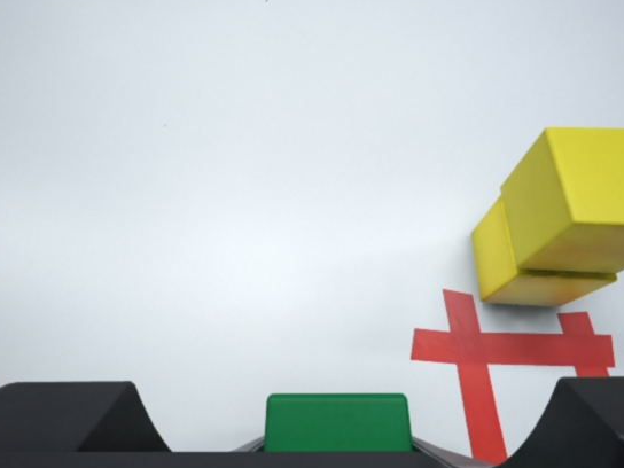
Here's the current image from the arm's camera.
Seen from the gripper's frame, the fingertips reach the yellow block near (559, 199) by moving 9.1 cm right, 9.3 cm up and 3.5 cm forward.
